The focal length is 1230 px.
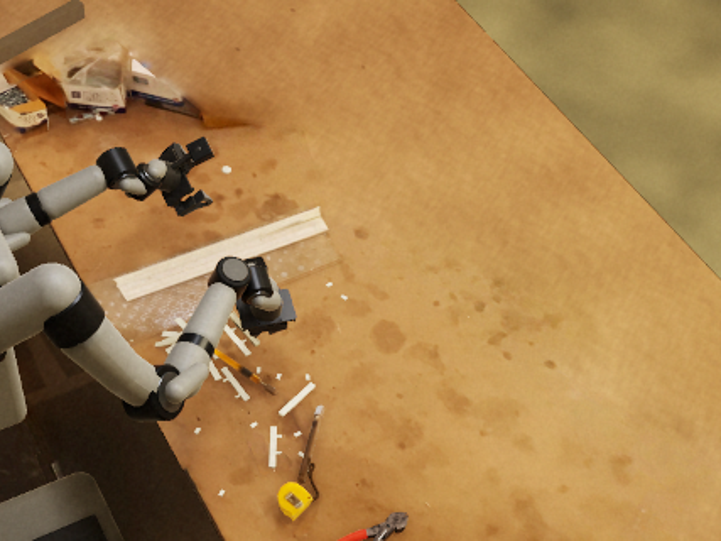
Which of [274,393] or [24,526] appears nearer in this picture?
[274,393]

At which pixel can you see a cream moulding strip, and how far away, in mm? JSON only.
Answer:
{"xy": [309, 227], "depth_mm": 2588}

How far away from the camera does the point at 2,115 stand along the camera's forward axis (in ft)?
8.782

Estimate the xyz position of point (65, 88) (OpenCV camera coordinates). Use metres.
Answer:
(-0.665, -0.408, 2.770)

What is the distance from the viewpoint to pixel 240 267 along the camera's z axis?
210.7 centimetres

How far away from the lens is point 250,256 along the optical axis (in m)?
2.525

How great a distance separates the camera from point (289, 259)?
2.534m

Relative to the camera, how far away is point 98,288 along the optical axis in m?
2.444

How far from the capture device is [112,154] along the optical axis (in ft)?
7.389

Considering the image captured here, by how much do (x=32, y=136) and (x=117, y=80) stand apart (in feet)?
0.806

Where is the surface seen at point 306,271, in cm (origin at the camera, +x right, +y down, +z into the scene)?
(-11.1, 0.2, 251.7)

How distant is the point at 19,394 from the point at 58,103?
0.912 m

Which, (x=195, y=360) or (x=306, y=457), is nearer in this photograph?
(x=195, y=360)

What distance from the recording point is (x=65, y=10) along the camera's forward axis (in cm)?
292.0

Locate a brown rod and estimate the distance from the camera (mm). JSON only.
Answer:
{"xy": [309, 442], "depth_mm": 2243}

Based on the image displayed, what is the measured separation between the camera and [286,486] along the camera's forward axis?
216.7 centimetres

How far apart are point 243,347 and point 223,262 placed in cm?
32.5

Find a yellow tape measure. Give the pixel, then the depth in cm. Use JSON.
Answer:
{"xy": [296, 504], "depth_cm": 214.5}

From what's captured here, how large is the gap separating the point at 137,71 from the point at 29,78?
241mm

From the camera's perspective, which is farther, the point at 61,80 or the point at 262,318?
the point at 61,80
